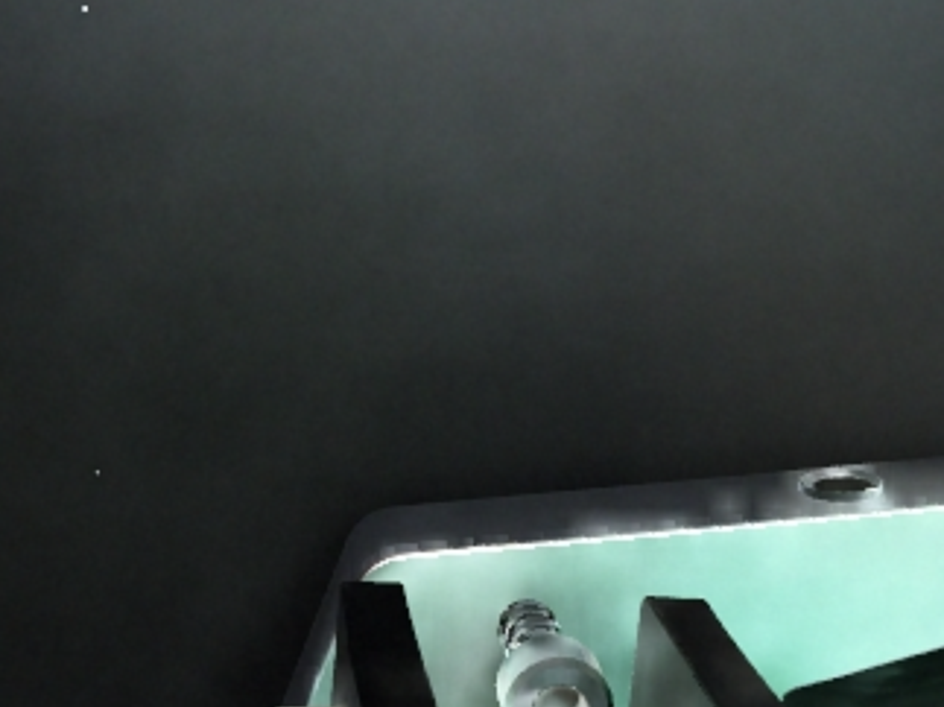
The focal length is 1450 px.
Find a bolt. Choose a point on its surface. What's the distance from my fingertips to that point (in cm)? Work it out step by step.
Where the fingertips would meet: pixel (511, 665), depth ≈ 16.7 cm
Bolt: pixel (547, 690), depth ≈ 17.1 cm
Forward = object depth − fingertip depth = 17.1 − 16.7 = 0.4 cm
Right of the fingertips ≈ 0.5 cm
Down from the fingertips ≈ 0.4 cm
Total distance = √(forward² + right² + down²) = √(0.4² + 0.5² + 0.4²) = 0.8 cm
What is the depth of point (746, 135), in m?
0.20
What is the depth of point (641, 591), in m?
0.19
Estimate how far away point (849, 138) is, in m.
0.20
